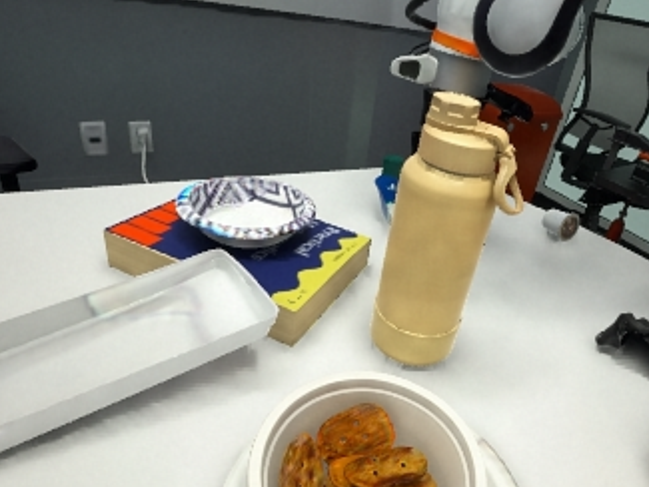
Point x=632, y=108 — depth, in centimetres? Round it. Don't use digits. One hundred ninety-eight centimetres
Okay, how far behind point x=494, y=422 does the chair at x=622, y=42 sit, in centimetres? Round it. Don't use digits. One hundred forty-five centimetres
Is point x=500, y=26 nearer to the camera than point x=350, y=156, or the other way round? Point x=500, y=26
